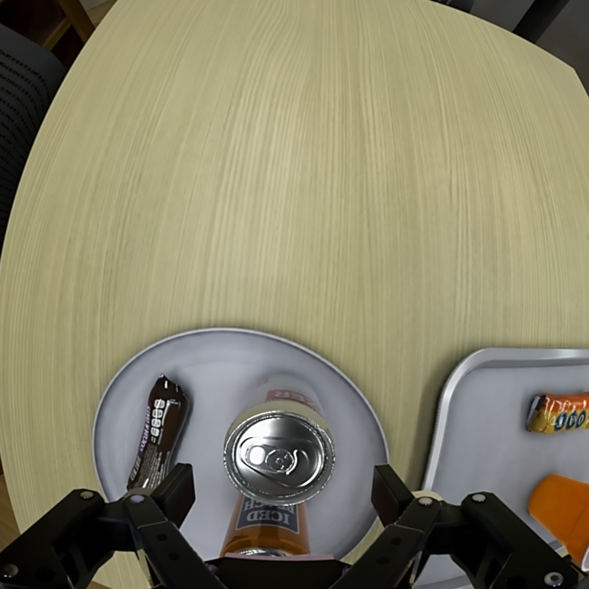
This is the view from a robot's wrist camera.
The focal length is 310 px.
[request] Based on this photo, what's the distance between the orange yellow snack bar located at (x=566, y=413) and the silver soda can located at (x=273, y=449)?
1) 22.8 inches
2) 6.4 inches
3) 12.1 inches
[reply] 3
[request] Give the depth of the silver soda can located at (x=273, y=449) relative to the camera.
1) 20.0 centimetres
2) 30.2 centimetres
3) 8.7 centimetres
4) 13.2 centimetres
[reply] 4
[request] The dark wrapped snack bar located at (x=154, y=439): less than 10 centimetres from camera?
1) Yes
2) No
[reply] 2
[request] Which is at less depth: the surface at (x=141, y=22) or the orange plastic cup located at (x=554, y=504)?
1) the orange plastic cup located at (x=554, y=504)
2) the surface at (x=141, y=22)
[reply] 1
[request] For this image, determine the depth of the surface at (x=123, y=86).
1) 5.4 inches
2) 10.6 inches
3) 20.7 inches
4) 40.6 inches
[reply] 2
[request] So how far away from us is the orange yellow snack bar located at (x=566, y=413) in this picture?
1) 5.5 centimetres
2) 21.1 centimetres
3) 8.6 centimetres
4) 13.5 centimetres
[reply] 2
